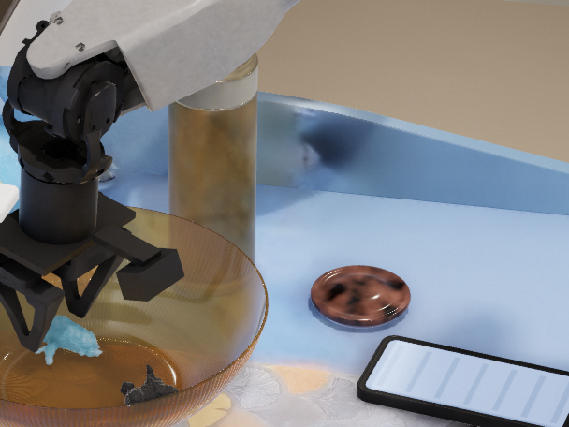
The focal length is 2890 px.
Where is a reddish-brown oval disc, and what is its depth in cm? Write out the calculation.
Position in the image: (390, 297)
Opposite edges: (310, 296), (410, 296)
Apparent size = 410 − 310 = 100 px
True size ≈ 7.8 cm
Distance = focal length × true size ÷ apparent size = 2890 × 7.8 ÷ 100 = 225.4 cm
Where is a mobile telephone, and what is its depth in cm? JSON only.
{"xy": [394, 377], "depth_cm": 217.1}
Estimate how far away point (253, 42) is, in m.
2.083
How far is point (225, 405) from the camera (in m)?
2.145
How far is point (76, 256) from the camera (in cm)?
211.1
